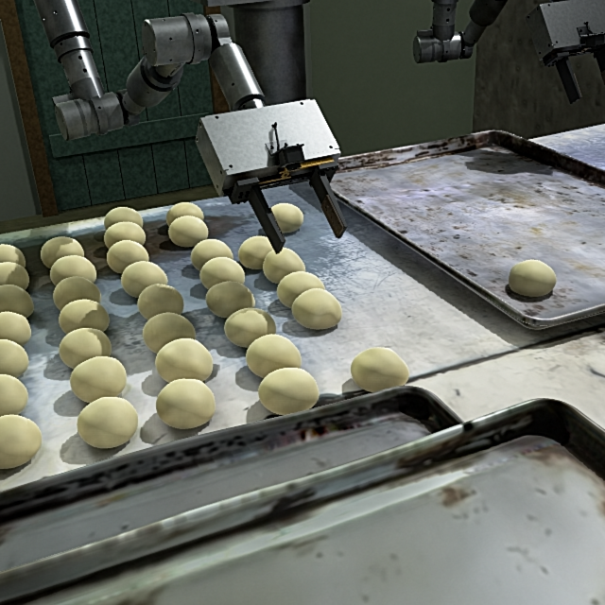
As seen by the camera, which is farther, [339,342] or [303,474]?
[339,342]

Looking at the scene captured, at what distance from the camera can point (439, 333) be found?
90.3 cm

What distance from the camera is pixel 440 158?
147.9cm

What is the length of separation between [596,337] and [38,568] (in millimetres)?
647

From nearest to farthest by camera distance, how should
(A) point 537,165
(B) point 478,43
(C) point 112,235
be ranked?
(C) point 112,235 → (A) point 537,165 → (B) point 478,43

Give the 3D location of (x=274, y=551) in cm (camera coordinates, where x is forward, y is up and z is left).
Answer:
(56.7, -18.5, 2.1)

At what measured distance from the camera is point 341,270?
1.066 metres

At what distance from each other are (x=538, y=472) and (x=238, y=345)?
38.2 centimetres

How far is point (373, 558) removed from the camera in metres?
0.558

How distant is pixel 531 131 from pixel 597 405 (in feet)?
5.916

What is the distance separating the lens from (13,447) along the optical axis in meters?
0.697

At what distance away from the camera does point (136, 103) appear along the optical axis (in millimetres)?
1151

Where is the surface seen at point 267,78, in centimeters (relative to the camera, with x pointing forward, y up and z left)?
(148.1, 43.3, 6.9)

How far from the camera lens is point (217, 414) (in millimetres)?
774

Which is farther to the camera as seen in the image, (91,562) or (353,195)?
(353,195)

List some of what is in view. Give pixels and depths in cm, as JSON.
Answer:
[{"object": "raw dough ball", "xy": [316, 302], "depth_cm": 91.1}]

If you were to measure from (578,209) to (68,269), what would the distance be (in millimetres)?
783

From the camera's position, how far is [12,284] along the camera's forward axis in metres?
1.009
